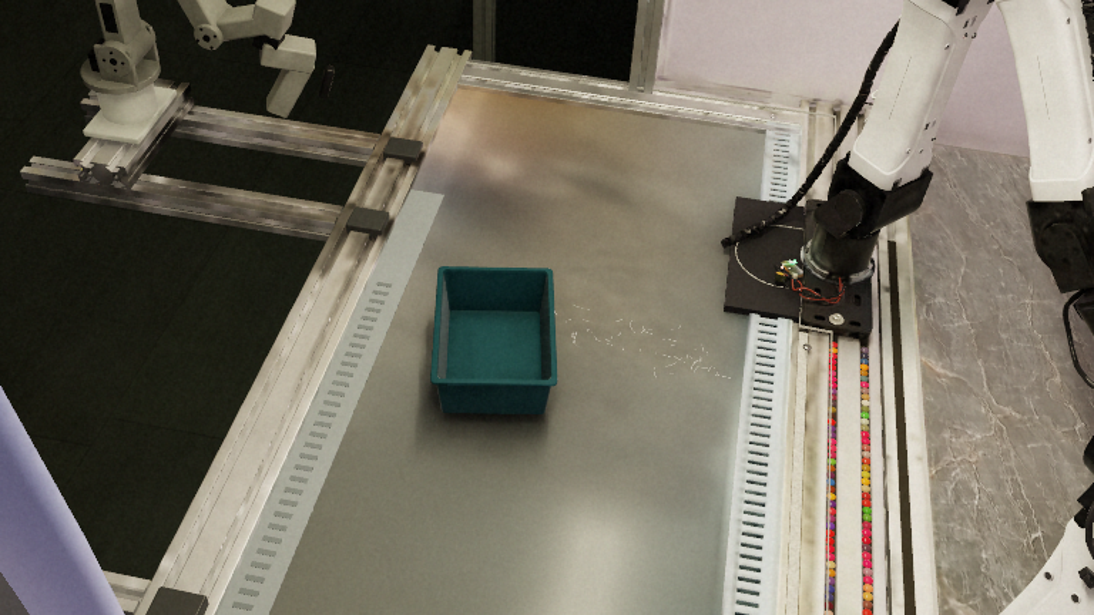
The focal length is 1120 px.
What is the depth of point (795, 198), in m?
1.206
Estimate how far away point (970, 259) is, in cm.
120.0
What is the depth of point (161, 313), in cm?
214.7
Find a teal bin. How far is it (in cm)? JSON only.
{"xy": [507, 339], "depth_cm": 107.1}
